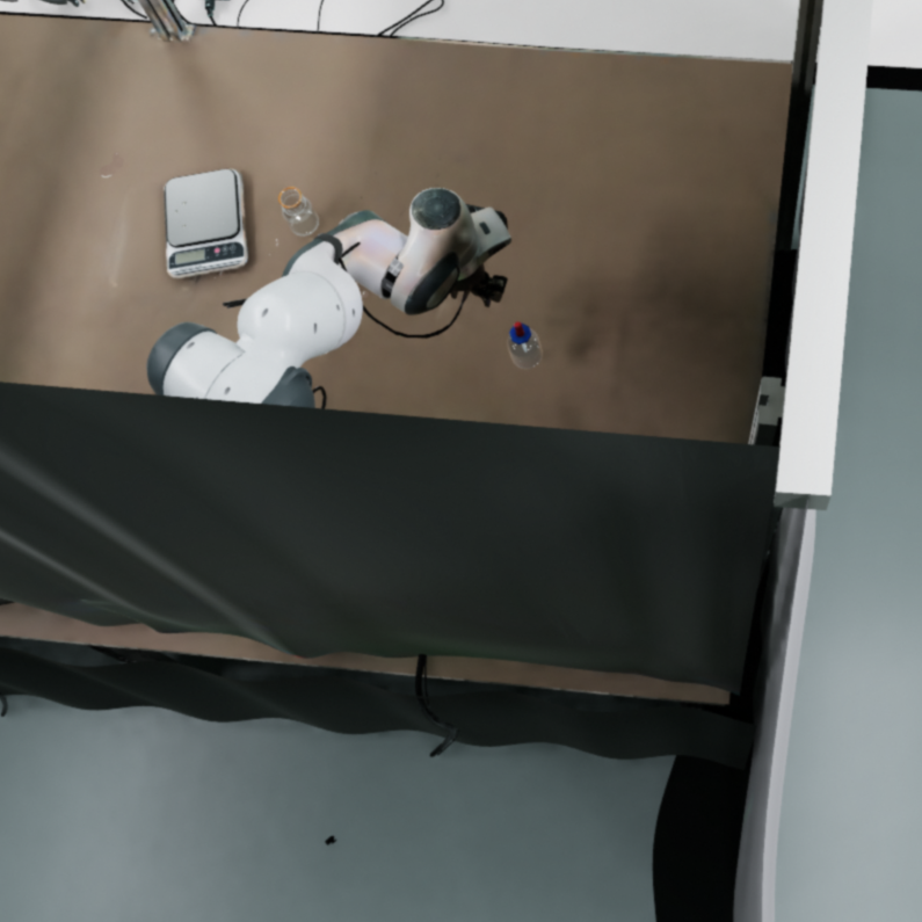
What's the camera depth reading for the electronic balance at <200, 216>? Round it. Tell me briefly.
Relative to the camera, the electronic balance at <200, 216> sits at a depth of 2.5 metres.

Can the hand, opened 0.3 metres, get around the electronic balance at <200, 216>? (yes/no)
yes

